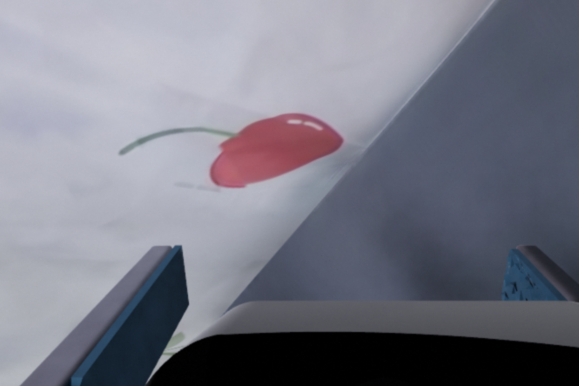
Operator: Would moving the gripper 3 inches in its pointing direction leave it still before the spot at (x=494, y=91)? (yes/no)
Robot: Yes.
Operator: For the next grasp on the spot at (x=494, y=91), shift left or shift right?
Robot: right
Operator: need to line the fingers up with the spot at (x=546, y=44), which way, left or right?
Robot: right
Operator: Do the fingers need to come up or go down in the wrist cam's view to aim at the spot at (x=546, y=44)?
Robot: up
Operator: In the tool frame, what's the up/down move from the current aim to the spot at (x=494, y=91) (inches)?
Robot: up 1.5
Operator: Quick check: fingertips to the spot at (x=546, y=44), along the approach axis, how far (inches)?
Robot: 6.2
